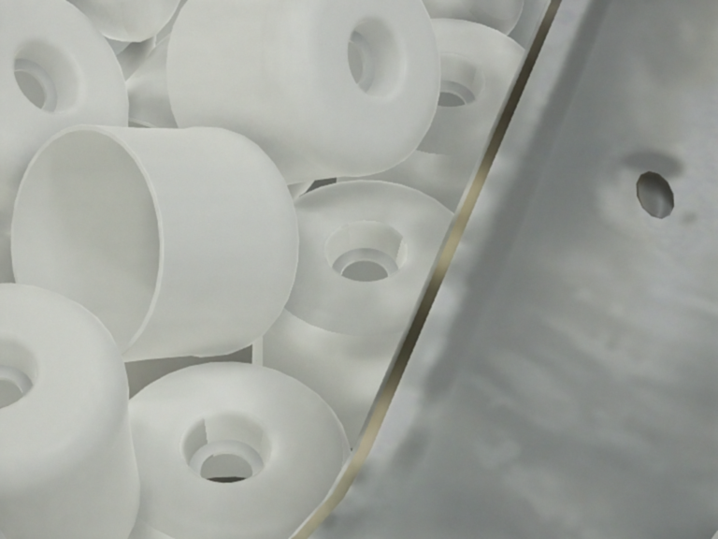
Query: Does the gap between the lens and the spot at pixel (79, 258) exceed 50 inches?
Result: no
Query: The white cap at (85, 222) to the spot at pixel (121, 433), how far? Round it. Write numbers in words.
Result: four inches
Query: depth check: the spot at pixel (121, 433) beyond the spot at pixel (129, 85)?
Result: no
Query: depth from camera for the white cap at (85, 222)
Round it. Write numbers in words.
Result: twenty-one inches
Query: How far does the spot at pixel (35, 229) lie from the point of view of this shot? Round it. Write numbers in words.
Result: twenty inches
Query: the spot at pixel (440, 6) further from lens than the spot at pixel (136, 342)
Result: yes
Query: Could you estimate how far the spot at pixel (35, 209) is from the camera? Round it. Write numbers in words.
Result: twenty inches
